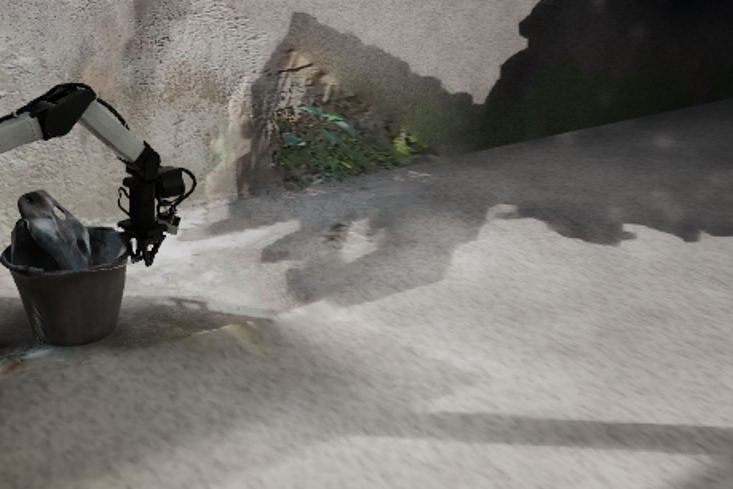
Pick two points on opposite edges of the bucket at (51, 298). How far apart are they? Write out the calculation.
Physical size ≈ 23.6 cm
Edge pixels: (22, 301), (125, 275)
Apparent size = √((125 − 22)² + (301 − 275)²) = 106 px
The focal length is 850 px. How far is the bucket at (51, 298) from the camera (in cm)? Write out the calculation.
Depth = focal length × physical size ÷ apparent size = 850 × 23.6 ÷ 106 = 189.2 cm
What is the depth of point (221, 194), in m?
3.00
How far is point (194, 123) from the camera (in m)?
2.86
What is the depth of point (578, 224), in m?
2.95
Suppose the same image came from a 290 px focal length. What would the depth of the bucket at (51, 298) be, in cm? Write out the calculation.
Depth = focal length × physical size ÷ apparent size = 290 × 23.6 ÷ 106 = 64.6 cm
